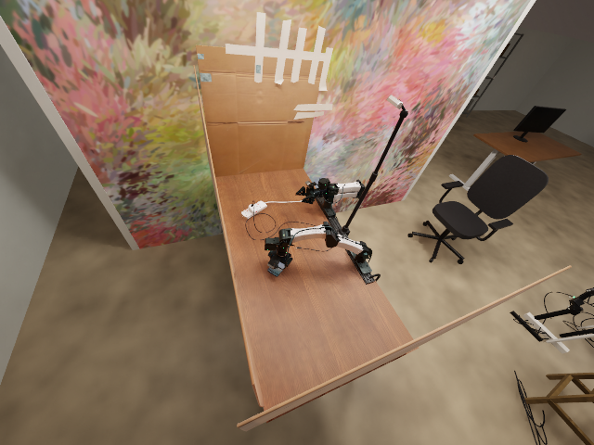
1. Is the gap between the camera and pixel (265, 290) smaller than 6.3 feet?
yes
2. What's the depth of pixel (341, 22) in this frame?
4.6 feet
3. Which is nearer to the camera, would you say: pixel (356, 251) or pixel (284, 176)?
pixel (356, 251)
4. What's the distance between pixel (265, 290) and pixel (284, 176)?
3.5 feet
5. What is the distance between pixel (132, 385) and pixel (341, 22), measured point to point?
8.7 feet
